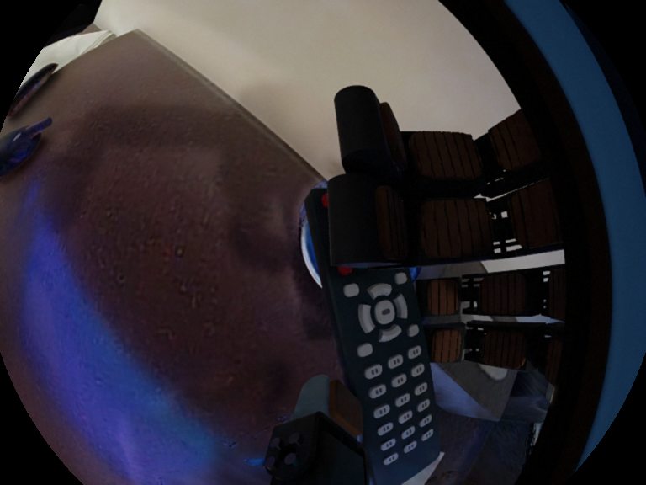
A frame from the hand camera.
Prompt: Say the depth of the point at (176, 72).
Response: 22.5 cm

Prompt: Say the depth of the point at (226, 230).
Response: 19.3 cm

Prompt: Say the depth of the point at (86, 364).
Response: 10.4 cm

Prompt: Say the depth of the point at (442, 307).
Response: 10.3 cm

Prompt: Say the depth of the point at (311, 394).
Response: 7.3 cm

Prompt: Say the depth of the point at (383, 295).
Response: 10.1 cm

